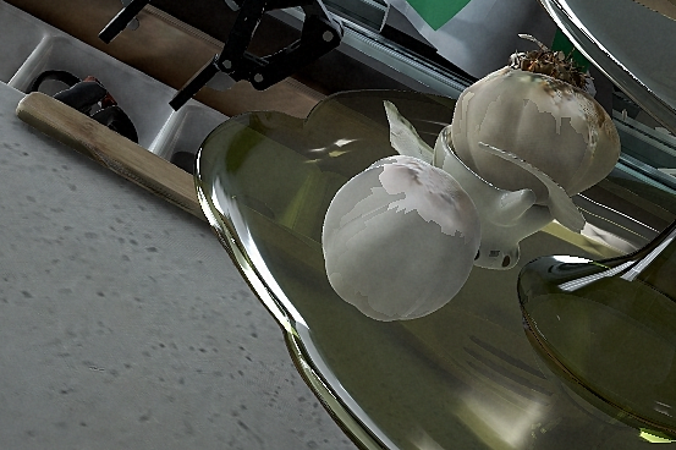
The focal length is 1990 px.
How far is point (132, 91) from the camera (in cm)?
123.9
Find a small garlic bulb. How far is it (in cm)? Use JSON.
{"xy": [421, 221], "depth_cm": 59.6}
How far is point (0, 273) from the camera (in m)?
0.77
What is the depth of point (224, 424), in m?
0.75
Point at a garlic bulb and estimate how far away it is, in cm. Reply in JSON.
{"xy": [561, 151], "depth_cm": 66.0}
